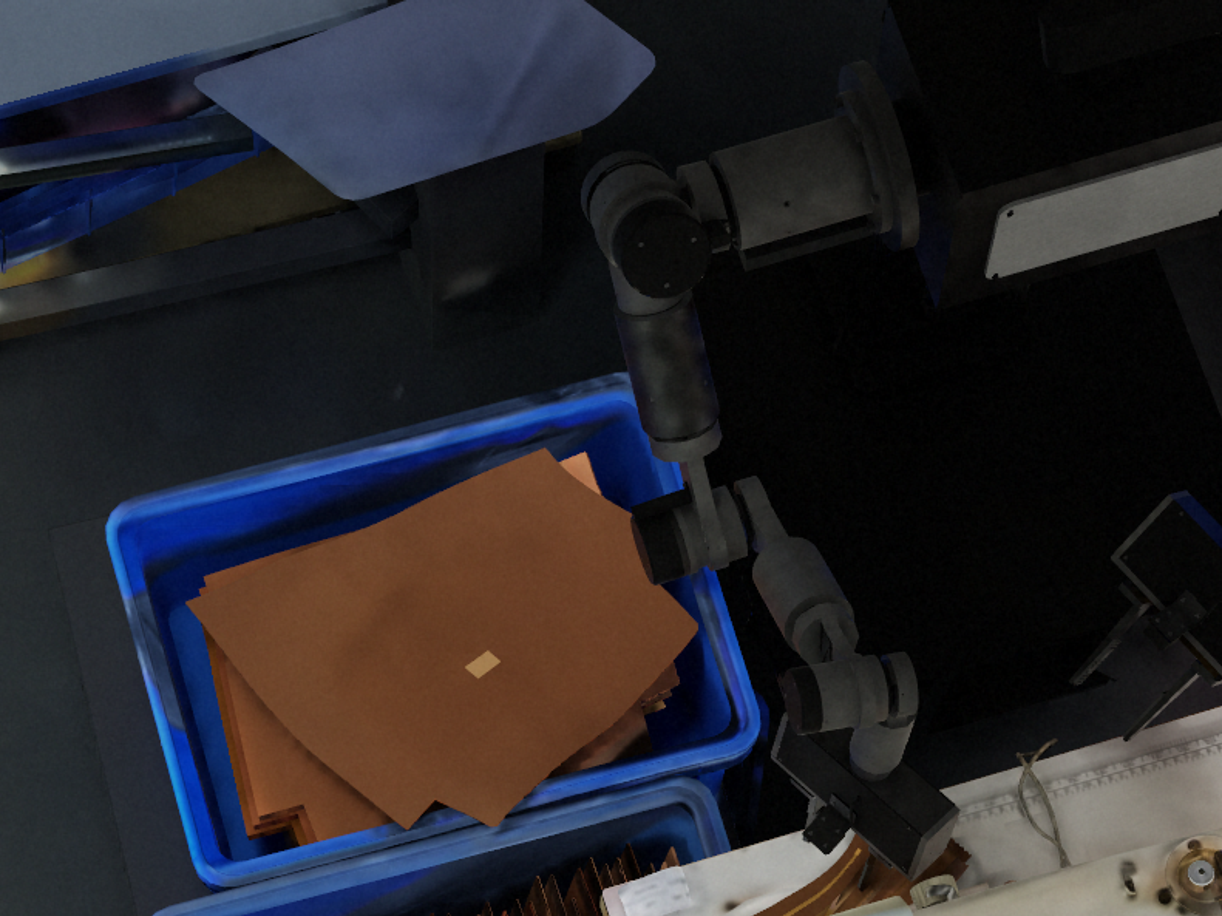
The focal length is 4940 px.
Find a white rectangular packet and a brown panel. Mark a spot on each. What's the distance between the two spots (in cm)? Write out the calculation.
White rectangular packet: at (643, 907), depth ≈ 420.1 cm
Brown panel: at (501, 688), depth ≈ 436.4 cm
Difference across the image ≈ 21.6 cm
Depth difference = 436.4 − 420.1 = 16.3 cm
Distance = √(difference across the image² + depth difference²) = √(21.6² + 16.3²) = 27.1 cm
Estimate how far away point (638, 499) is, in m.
4.563
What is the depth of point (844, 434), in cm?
483.4
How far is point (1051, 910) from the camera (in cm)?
398.6
